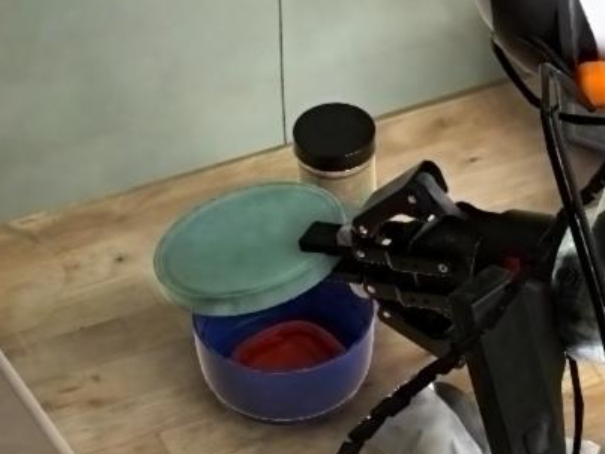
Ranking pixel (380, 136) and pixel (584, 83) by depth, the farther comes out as pixel (380, 136).
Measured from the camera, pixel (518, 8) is 2.78 m away.
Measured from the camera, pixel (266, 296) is 3.38 m away.
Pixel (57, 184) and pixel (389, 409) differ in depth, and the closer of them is pixel (389, 409).
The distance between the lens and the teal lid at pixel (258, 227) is 3.43 m.
